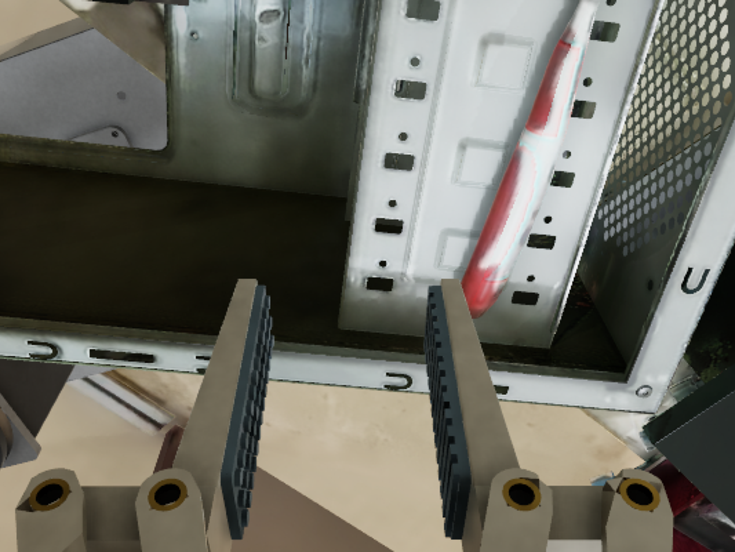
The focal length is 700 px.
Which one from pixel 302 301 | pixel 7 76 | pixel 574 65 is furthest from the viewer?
pixel 7 76

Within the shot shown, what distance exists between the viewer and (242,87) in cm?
37.0

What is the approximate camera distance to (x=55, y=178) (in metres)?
0.378

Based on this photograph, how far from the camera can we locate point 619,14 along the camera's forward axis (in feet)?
0.743

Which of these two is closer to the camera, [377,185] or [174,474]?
[174,474]

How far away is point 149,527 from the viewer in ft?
0.338

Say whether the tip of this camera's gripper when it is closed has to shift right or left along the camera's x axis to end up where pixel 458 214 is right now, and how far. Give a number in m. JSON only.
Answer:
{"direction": "right", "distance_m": 0.039}

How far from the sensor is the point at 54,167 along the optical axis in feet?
1.276

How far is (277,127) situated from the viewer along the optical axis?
1.244 ft

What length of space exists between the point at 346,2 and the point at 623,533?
0.993 ft

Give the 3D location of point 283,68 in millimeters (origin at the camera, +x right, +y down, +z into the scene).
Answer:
(-44, -109, 364)

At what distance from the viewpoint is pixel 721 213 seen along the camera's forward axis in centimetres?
22.4

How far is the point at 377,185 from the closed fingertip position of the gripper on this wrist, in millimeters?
99

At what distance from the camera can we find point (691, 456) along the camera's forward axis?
364 millimetres

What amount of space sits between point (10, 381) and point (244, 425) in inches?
25.51

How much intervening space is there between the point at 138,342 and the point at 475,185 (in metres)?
0.134

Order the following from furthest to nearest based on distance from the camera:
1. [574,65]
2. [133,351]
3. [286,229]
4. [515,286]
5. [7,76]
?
1. [7,76]
2. [286,229]
3. [515,286]
4. [133,351]
5. [574,65]

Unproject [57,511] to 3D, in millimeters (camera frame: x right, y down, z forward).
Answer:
(-47, 36, 105)

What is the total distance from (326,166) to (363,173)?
0.464 feet

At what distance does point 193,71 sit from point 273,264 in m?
0.117

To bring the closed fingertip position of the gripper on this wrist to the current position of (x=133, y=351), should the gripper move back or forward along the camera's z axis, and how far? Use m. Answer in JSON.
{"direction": "forward", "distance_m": 0.082}

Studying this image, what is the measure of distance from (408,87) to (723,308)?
251mm

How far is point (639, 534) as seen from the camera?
0.103 metres

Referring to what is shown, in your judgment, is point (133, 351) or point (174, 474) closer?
point (174, 474)

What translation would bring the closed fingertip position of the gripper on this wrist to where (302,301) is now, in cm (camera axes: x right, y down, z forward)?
(-2.4, 0.2, 13.8)

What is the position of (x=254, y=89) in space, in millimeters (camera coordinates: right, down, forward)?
(-60, -99, 369)

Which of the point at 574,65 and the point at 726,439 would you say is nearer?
the point at 574,65
